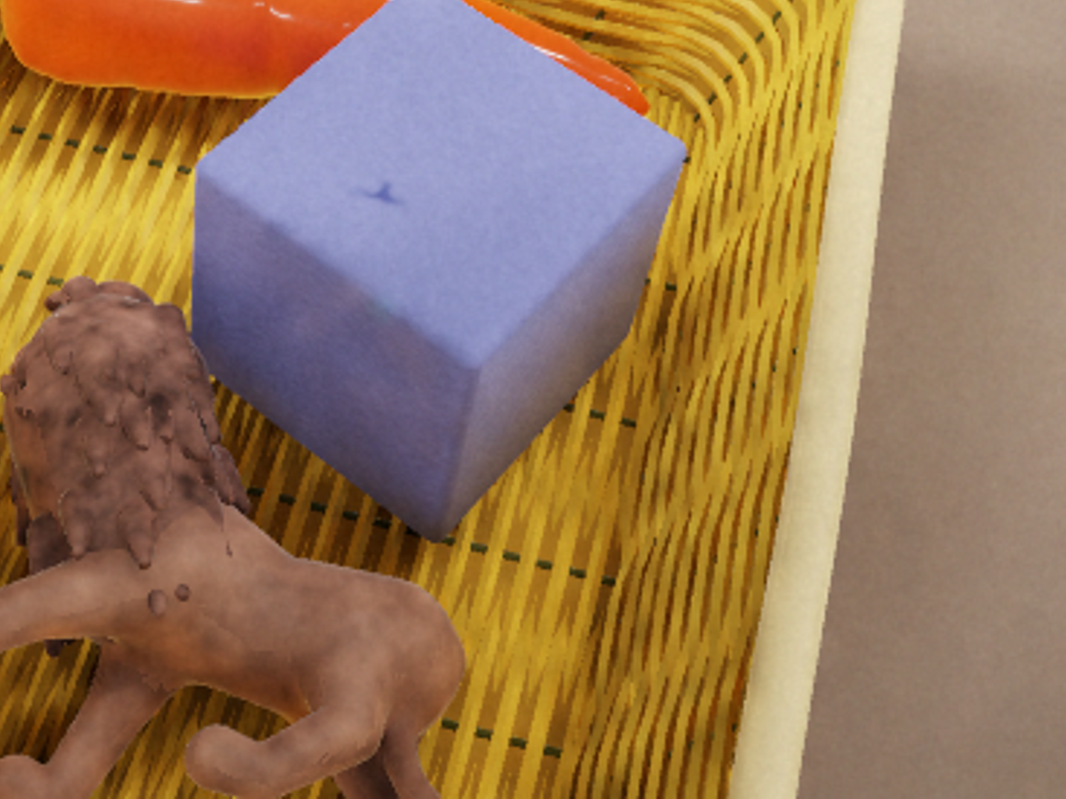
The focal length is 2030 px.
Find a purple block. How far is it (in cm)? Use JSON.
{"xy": [533, 219], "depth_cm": 33.7}
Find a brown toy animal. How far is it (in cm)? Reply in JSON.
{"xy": [88, 376], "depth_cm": 33.4}
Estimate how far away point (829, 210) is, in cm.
34.4
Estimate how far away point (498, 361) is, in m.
0.325
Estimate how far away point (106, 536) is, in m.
0.321
